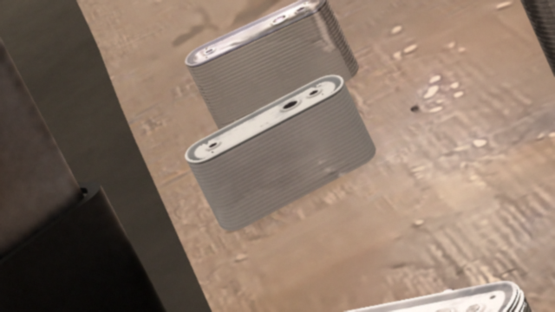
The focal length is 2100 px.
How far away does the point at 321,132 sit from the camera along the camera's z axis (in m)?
1.17

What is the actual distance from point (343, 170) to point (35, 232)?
0.18 metres

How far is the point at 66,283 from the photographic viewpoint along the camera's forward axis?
1.18 m

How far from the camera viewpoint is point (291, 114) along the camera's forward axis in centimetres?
116.1

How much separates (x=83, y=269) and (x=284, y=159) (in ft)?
0.43

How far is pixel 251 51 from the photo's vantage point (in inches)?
51.81

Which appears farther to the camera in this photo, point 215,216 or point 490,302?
point 215,216

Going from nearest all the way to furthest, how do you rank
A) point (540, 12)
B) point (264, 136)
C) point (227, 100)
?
1. point (540, 12)
2. point (264, 136)
3. point (227, 100)

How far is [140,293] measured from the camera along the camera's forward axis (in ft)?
3.98

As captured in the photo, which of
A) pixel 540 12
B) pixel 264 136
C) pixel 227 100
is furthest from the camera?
pixel 227 100

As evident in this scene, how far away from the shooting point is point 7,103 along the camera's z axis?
117.1 centimetres

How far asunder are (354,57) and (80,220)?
240mm

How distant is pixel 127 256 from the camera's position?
121.0 centimetres

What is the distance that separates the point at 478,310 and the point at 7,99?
0.43 meters

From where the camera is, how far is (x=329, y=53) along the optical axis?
1318 millimetres

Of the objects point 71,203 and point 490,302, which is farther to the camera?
point 71,203

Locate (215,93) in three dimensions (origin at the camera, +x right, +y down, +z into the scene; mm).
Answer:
(-39, -40, 1324)

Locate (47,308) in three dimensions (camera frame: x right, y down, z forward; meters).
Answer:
(-0.129, 0.086, 1.177)

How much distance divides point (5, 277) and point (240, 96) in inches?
9.17

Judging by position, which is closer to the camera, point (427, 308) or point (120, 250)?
point (427, 308)

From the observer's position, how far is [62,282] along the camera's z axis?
1183 millimetres

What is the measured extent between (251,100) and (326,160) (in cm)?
16.4

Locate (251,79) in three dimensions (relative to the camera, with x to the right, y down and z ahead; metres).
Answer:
(-0.017, -0.048, 1.322)
